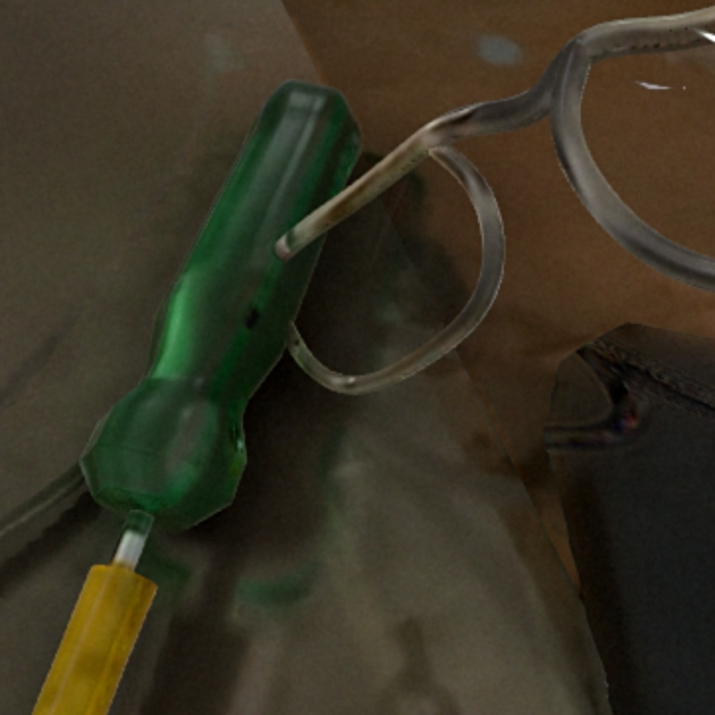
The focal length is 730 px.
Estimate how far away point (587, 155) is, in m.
0.091
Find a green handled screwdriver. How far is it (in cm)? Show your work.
Position in the image: (224, 334)
Edges: (104, 414), (238, 481)
Size in the image = √((238 - 104)² + (481 - 414)²) = 150 px
Real size ≈ 2.4 cm
Depth = focal length × real size / size in the image = 730 × 2.4 / 150 = 11.7 cm
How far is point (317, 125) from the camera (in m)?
0.162
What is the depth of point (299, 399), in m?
0.152
